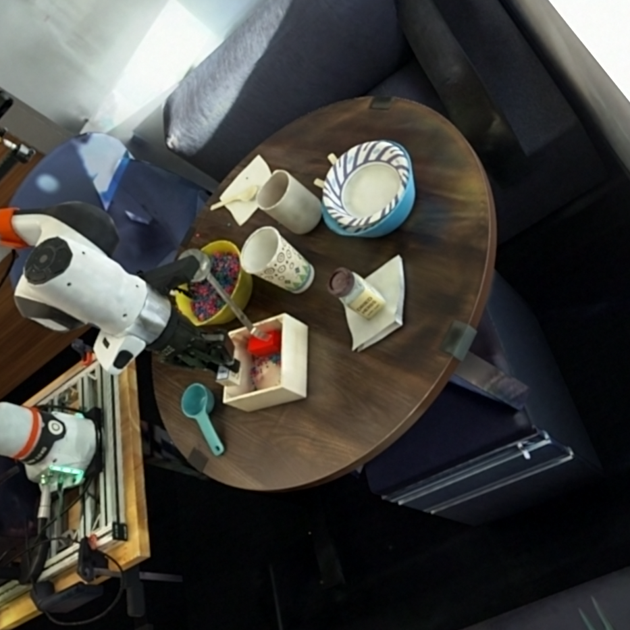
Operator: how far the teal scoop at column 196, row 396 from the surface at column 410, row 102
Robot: 67 cm
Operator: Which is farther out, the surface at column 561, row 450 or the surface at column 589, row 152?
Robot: the surface at column 589, row 152
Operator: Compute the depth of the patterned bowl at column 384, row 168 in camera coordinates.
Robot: 110 cm
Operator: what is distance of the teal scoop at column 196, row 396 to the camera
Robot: 123 cm
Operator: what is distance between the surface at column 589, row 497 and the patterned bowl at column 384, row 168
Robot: 114 cm
